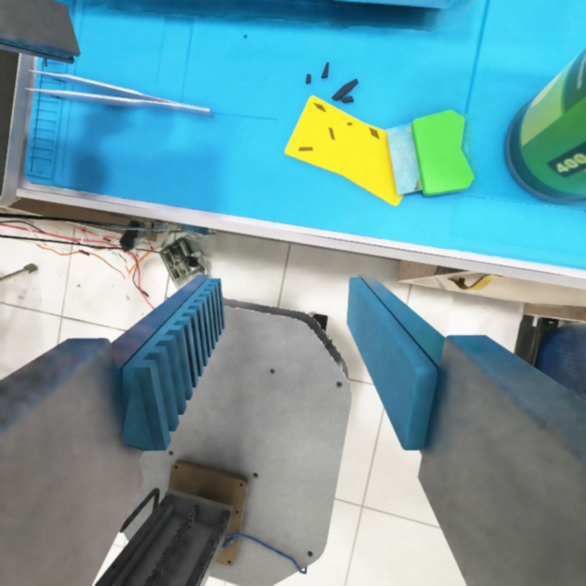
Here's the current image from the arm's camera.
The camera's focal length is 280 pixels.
point (151, 73) ↔ the green scraper at (440, 168) distance: 19cm
point-to-point distance the yellow card at (313, 142)–point (3, 168): 21cm
the green scraper at (440, 168) z-depth: 16cm
nearest pick (point (3, 168), the yellow card at (313, 142)): The yellow card at (313, 142)
